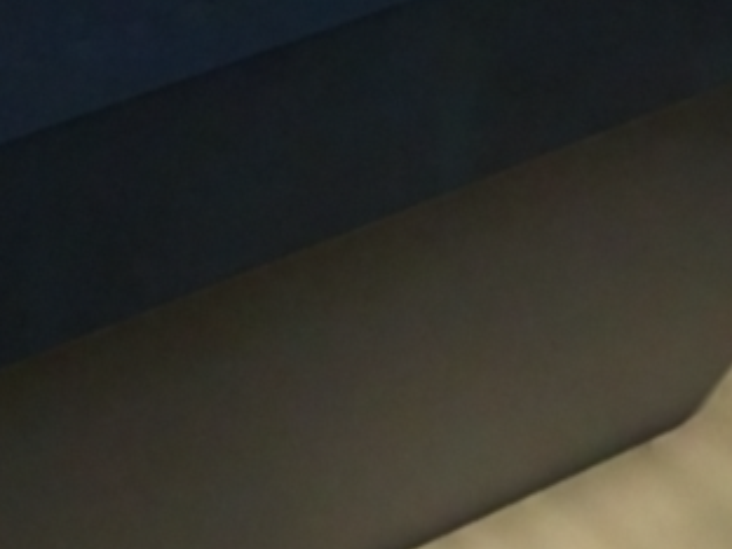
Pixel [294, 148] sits nineteen centimetres from the camera.
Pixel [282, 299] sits twenty-three centimetres from the camera.
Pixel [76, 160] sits seventeen centimetres from the camera.
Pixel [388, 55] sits nineteen centimetres from the camera.
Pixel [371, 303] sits twenty-four centimetres from the camera.
